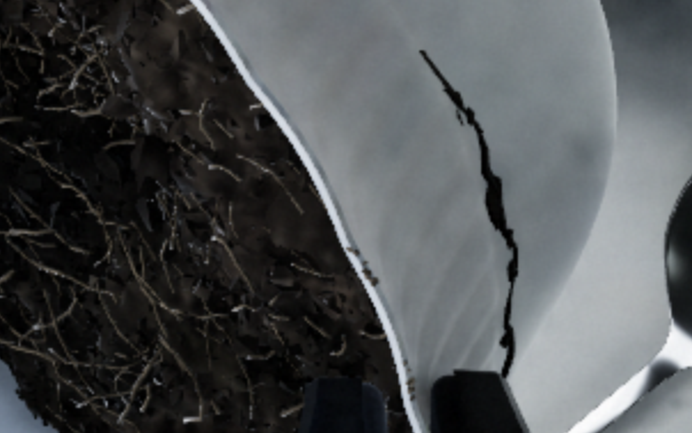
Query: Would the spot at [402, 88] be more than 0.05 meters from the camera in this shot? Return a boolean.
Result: True
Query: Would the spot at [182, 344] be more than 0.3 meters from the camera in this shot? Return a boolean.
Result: False
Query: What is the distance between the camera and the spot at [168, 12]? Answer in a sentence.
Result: Along the camera's viewing axis, the spot at [168, 12] is 0.146 meters out.
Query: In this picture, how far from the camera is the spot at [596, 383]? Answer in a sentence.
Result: Looking through the camera, the spot at [596, 383] is about 0.258 meters away.
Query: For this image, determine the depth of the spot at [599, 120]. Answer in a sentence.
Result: From the lens, the spot at [599, 120] is about 0.163 meters away.
